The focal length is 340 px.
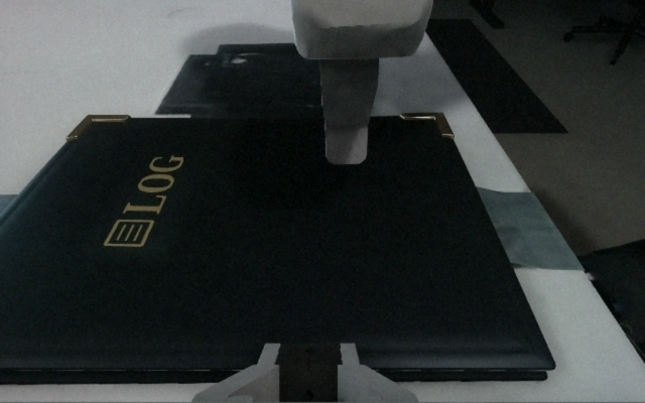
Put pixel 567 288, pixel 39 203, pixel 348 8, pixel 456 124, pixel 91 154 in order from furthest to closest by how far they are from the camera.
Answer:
pixel 456 124 → pixel 91 154 → pixel 39 203 → pixel 567 288 → pixel 348 8

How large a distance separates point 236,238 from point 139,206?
2.12 inches

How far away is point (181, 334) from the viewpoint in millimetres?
120

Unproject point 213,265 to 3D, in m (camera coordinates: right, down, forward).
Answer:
(-0.045, 0.026, 0.139)

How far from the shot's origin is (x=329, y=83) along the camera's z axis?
0.404 feet

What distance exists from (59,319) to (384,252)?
0.125 meters

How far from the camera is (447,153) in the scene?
190 mm

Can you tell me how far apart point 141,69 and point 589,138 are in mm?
1781

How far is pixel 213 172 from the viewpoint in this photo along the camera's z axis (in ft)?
0.592

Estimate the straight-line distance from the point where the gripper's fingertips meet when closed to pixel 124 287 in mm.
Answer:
79

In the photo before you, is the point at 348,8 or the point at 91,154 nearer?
the point at 348,8

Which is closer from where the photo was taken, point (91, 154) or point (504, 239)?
point (504, 239)

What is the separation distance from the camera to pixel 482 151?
0.689 ft

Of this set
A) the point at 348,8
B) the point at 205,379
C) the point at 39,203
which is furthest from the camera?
the point at 39,203

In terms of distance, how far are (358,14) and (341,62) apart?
0.126ft

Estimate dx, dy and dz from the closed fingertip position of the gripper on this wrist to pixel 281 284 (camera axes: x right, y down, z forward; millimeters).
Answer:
(-12, -22, 19)

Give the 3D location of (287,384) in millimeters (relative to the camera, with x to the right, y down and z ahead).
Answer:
(-10, 51, 95)

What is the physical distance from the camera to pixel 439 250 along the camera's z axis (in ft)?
0.471

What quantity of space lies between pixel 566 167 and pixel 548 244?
4.828 ft

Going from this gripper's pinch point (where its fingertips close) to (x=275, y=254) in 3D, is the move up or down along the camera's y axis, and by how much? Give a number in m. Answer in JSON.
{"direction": "up", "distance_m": 0.032}

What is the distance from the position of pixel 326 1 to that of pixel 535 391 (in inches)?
5.45

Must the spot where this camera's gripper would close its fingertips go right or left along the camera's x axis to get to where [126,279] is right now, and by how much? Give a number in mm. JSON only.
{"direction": "left", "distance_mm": 74}

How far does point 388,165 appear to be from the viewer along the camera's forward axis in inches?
7.20

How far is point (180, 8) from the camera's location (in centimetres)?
41.2

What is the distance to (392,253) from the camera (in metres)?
0.143

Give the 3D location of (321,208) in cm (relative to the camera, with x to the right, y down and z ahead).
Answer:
(0.0, 0.3, 16.1)

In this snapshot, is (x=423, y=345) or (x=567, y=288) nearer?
(x=423, y=345)
